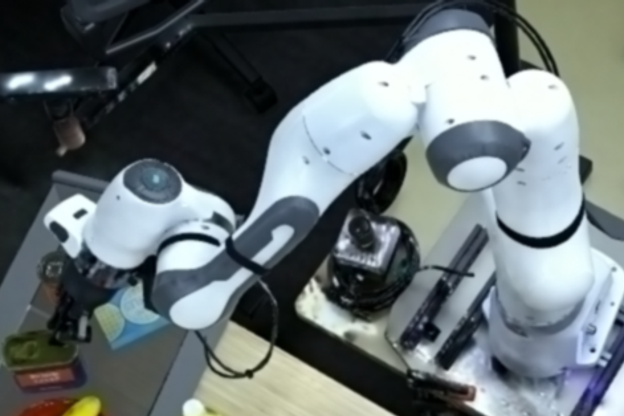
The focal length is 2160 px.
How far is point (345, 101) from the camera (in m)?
2.462
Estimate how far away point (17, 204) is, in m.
4.298
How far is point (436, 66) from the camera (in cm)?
247.5
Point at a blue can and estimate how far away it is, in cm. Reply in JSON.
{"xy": [24, 349], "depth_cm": 288.5}
